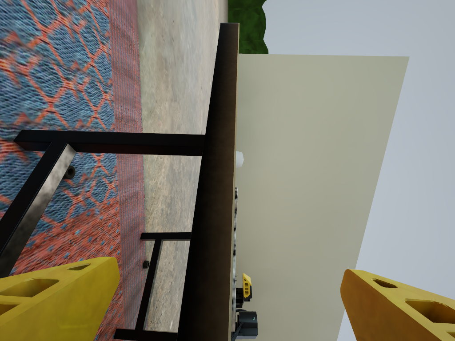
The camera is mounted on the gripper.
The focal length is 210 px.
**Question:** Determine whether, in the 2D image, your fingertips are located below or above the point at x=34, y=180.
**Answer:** In the 2D image, the fingertips are below the point at x=34, y=180.

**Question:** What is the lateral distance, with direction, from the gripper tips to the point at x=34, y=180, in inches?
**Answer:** Roughly 8.8 inches to the left.

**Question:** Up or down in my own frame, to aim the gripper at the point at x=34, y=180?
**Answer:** It's down.

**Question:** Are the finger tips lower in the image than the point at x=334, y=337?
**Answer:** No.

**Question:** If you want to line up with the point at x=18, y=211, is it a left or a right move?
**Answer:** Left, as far as I can tell.

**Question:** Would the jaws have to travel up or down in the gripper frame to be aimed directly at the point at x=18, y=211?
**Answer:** It's down.

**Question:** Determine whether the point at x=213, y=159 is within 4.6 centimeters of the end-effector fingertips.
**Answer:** No

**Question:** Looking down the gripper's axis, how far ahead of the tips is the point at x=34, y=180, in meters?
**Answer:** The point at x=34, y=180: 0.141 meters.

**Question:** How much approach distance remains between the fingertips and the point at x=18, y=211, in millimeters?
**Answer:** 112 millimeters along the approach axis.

